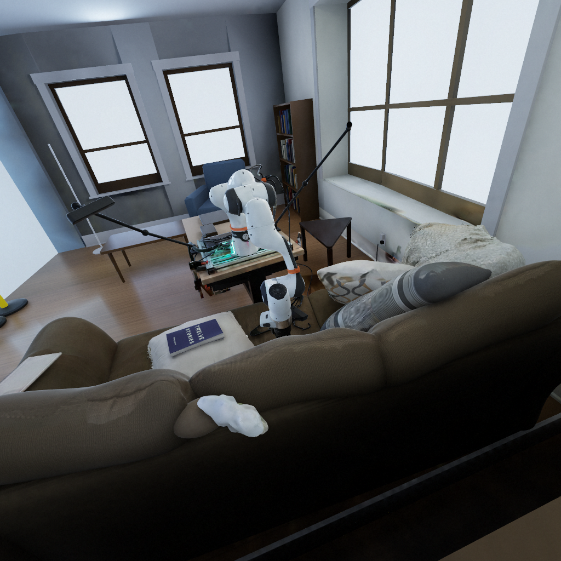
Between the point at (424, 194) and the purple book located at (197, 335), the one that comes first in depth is the purple book located at (197, 335).
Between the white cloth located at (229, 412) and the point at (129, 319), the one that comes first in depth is the white cloth located at (229, 412).
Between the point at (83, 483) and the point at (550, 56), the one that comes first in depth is the point at (83, 483).
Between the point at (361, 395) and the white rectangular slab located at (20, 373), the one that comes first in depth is the point at (361, 395).
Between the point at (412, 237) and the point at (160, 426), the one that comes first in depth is the point at (160, 426).
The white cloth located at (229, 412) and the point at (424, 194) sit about 94.2 inches from each other.
